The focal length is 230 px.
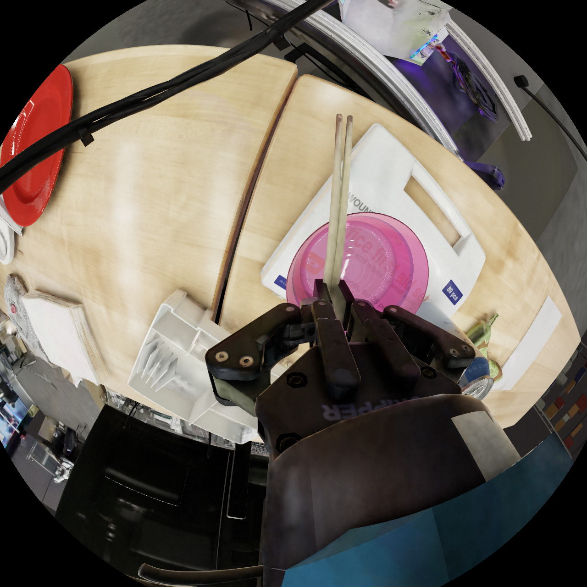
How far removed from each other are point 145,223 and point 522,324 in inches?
26.78

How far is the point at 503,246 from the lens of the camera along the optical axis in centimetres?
22.7

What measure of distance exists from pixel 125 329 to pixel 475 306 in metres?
0.54

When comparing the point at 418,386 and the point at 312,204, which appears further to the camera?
the point at 312,204

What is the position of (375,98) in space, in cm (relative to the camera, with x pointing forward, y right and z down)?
(26.3, 13.9, -32.9)

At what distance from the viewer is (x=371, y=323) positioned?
0.10m

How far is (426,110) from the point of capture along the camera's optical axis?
220 millimetres

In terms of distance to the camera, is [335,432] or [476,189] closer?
[335,432]

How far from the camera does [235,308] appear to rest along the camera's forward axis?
0.847 feet

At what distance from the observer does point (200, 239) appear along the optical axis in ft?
0.72

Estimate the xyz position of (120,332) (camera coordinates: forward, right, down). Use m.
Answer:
(0.273, -0.266, 0.060)

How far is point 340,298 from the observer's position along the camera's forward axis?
0.15m

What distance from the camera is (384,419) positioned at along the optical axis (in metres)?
0.04

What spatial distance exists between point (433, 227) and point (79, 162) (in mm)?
433

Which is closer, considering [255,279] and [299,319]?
[299,319]

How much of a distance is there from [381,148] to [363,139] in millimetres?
19

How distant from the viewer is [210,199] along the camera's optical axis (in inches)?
7.94
